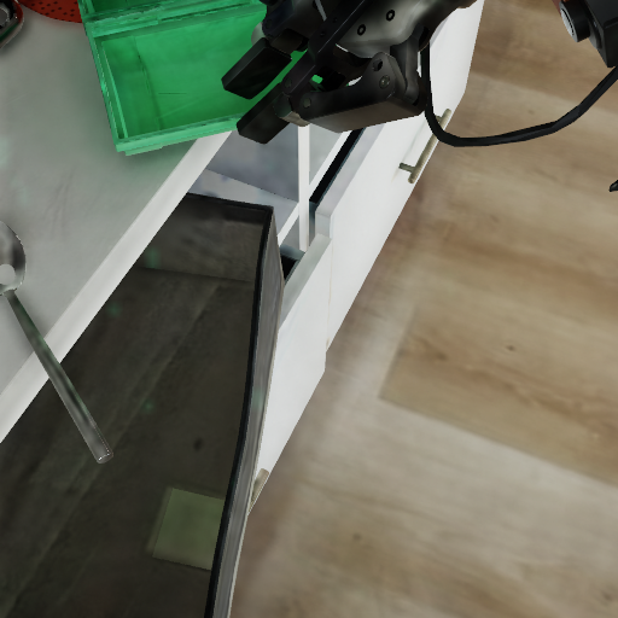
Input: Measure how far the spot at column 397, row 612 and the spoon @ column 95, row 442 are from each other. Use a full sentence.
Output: The spot at column 397, row 612 and the spoon @ column 95, row 442 sit about 645mm from each other.
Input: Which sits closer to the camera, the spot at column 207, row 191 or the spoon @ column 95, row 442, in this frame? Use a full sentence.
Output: Between the spot at column 207, row 191 and the spoon @ column 95, row 442, the one that comes first in depth is the spoon @ column 95, row 442.
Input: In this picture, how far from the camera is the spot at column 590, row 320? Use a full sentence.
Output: The range from the camera to the spot at column 590, row 320 is 1110mm.
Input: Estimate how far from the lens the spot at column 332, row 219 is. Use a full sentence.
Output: In this image, the depth of the spot at column 332, row 219 is roughly 734mm.
